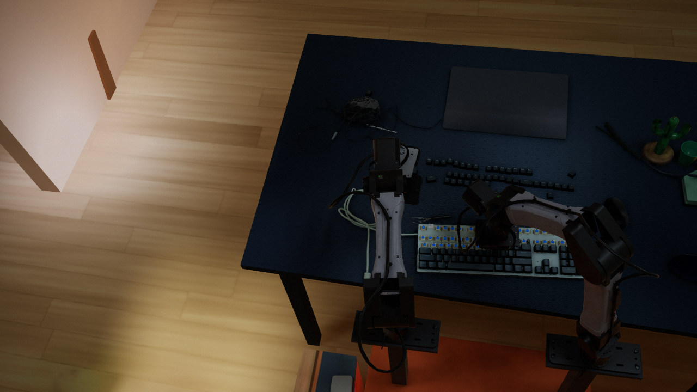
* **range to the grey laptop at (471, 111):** 1.90 m
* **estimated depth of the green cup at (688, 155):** 1.68 m
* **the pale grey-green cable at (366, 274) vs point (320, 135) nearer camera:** the pale grey-green cable at (366, 274)
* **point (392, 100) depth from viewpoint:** 1.98 m
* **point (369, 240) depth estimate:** 1.70 m
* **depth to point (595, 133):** 1.83 m
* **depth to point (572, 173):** 1.75 m
